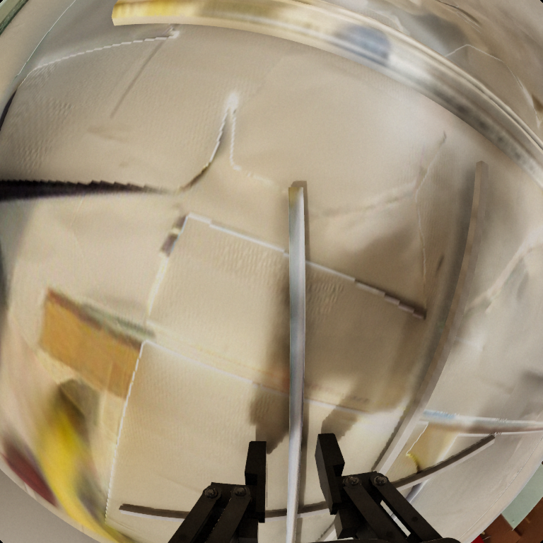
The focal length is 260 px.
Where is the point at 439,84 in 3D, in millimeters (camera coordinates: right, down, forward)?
(79, -88, 84)

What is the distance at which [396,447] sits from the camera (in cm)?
9.3

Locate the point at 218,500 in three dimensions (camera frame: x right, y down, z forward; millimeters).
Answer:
(-18, 79, 65)

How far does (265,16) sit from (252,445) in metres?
0.19

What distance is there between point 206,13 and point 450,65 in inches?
5.03

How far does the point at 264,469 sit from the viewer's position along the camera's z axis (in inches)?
3.20

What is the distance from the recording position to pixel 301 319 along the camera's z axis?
3.65 inches

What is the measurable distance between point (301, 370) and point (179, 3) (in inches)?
7.30

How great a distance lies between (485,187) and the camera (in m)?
0.08

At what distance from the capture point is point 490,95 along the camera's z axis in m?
0.09

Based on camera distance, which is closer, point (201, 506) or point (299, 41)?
point (201, 506)

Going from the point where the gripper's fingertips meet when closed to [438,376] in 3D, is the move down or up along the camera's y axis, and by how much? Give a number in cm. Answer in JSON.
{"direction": "up", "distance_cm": 3.4}

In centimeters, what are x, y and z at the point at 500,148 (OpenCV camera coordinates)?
(12.4, -6.6, 9.3)

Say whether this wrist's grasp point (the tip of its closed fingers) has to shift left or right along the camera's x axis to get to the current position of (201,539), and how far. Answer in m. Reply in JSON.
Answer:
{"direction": "left", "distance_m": 0.033}

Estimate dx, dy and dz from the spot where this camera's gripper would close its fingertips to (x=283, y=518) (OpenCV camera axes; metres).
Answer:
(-0.002, 0.060, 0.003)

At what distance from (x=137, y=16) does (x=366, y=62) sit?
0.421ft

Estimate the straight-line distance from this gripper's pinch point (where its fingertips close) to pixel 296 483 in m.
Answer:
0.02

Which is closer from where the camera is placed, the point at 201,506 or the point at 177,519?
the point at 201,506

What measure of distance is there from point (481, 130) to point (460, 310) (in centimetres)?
9.4

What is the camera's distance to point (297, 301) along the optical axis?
92mm

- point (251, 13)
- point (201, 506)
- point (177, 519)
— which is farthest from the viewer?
point (177, 519)

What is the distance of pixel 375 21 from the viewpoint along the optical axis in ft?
0.27

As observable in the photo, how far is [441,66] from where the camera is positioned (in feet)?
0.27

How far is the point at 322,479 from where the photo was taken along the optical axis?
0.08 metres

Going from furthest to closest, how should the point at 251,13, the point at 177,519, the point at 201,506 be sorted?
the point at 177,519 > the point at 251,13 > the point at 201,506

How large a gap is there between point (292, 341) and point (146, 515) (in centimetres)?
15.8
